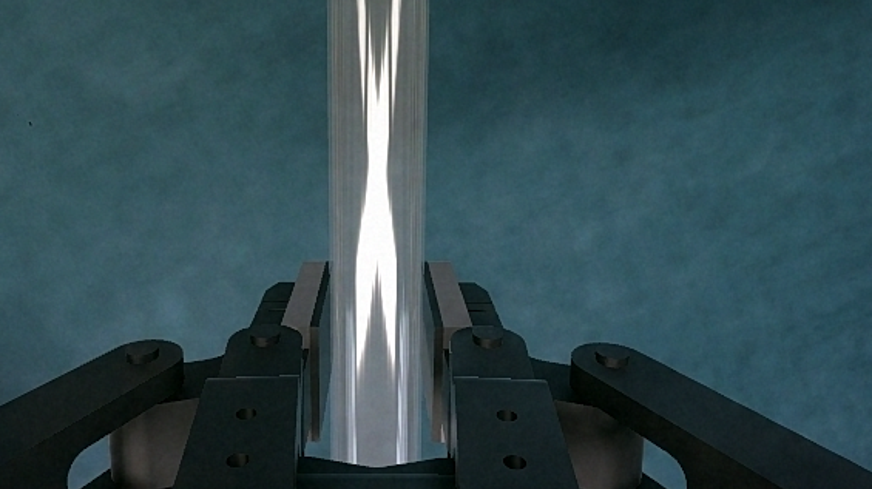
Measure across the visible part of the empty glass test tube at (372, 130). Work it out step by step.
True size ≈ 1.9 cm
Edge pixels: (329, 130), (427, 130)
Size in pixels = 427 − 329 = 98 px
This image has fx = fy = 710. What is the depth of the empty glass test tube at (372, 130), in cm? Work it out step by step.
Distance = focal length × true size ÷ size in pixels = 710 × 1.9 ÷ 98 = 13.8 cm
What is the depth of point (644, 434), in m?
0.096
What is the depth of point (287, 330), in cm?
11.8
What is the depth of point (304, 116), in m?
0.252
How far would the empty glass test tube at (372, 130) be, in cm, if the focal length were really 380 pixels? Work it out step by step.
Distance = focal length × true size ÷ size in pixels = 380 × 1.9 ÷ 98 = 7.4 cm
